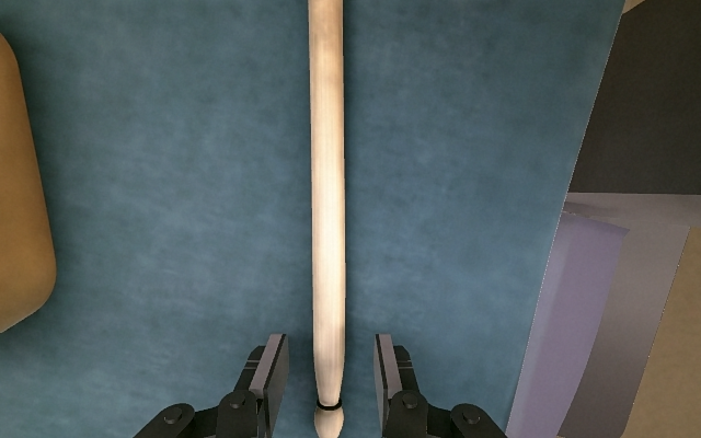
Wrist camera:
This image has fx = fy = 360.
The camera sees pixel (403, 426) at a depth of 109mm.
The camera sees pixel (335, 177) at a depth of 159mm.
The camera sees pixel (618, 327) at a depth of 747mm.
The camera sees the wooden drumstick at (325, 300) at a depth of 163mm.
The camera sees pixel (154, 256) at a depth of 177mm.
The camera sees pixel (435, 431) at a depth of 113mm.
